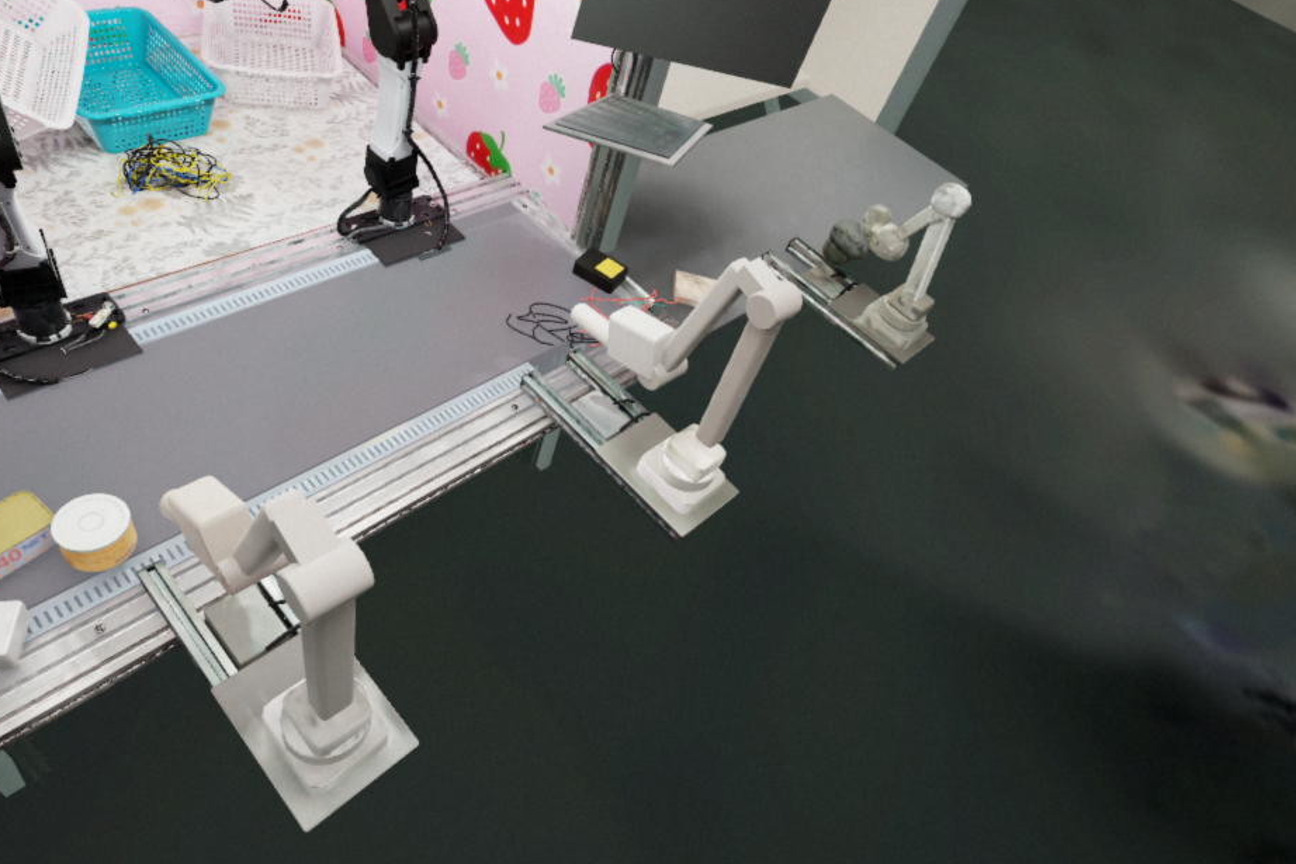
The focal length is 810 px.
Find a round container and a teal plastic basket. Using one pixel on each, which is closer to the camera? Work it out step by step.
Round container: pixel (97, 528), depth ≈ 98.2 cm
Teal plastic basket: pixel (197, 122), depth ≈ 156.9 cm
Compare the depths: 98.2 < 156.9
Closer to the camera: round container
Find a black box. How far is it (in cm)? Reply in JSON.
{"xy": [598, 276], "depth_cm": 158.0}
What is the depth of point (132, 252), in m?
1.365
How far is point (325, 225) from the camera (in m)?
1.529
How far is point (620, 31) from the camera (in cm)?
124.7
